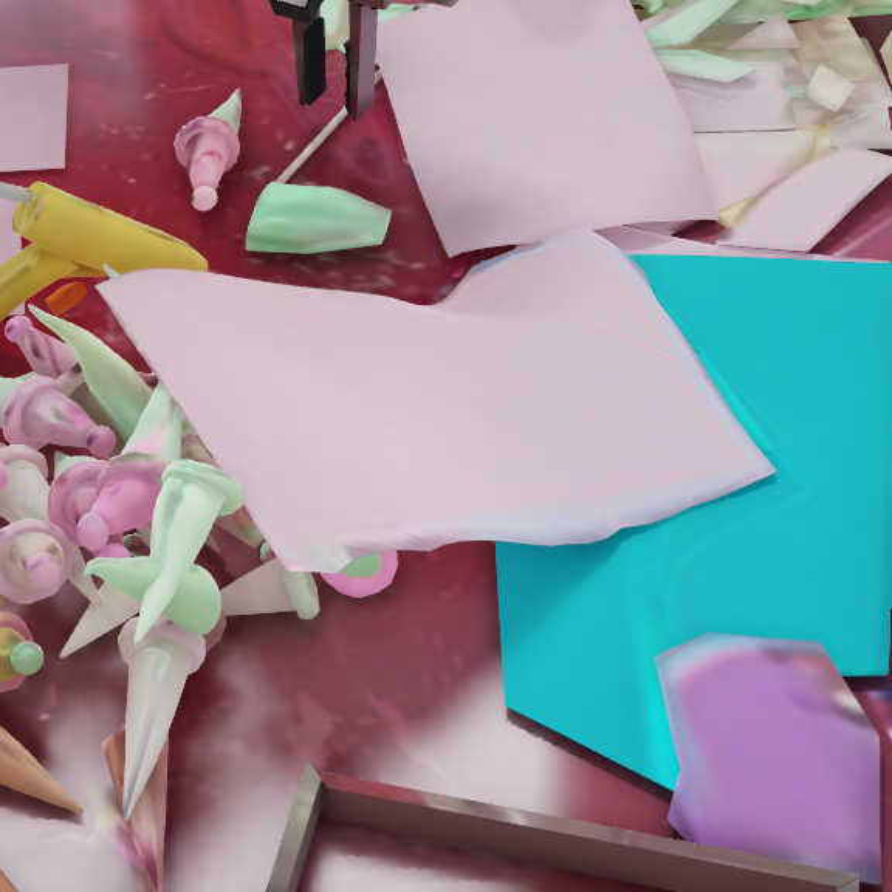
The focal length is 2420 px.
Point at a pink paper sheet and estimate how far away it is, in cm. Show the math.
Pixel: (497, 144)
Edges: (401, 136), (676, 97)
Apparent size = sqrt((676 - 401)^2 + (136 - 97)^2) = 278 px
Physical size ≈ 15.3 cm
Distance from the camera = focal length * physical size / apparent size = 2420 * 15.3 / 278 = 133.2 cm
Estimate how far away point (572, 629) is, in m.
1.071
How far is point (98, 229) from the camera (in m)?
1.190
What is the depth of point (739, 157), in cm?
132.9
